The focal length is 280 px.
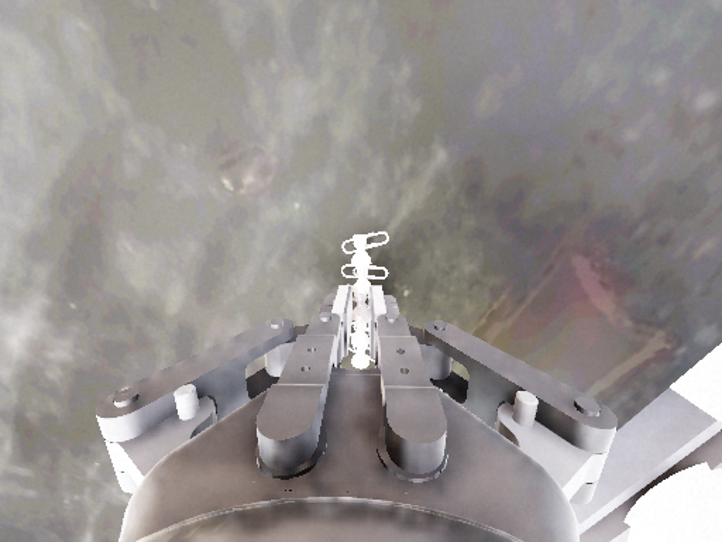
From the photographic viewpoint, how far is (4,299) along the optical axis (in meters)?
0.19

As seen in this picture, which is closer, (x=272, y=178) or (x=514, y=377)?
(x=514, y=377)

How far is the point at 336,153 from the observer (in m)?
0.16

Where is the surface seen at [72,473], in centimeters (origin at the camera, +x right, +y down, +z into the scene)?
(-24.4, 17.1, 23.9)

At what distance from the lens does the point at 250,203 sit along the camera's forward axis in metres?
0.17

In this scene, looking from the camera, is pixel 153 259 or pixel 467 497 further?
pixel 153 259

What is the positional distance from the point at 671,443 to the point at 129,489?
358mm

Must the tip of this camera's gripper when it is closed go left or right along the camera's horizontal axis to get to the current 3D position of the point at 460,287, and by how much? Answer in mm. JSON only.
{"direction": "right", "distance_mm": 65}

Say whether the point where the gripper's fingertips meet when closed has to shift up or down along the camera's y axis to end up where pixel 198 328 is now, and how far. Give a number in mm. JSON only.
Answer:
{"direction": "down", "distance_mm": 20}

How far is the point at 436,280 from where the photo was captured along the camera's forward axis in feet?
0.60

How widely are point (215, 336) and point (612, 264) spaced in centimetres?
26.4

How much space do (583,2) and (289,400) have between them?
0.704 feet

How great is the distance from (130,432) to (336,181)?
0.455 feet

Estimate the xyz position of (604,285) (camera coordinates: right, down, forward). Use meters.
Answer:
(0.156, 0.009, 0.181)

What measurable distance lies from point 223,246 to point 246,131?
0.07 meters

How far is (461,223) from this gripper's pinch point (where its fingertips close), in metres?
0.08

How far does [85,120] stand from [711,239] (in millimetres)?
370

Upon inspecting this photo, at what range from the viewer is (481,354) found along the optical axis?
0.299ft

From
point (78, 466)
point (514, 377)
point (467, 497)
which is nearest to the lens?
point (467, 497)

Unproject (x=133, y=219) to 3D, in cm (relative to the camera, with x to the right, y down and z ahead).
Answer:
(-13.9, -3.1, 17.3)

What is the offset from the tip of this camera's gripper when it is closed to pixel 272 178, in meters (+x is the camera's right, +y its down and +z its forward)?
(-0.051, -0.073, 0.011)

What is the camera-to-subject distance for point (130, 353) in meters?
0.20

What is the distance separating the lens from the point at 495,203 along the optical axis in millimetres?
167

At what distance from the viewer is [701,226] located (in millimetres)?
169

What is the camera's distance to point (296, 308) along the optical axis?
18.9 centimetres

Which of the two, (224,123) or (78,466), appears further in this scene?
(78,466)

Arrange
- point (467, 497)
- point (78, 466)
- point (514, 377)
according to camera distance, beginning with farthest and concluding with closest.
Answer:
point (78, 466) → point (514, 377) → point (467, 497)
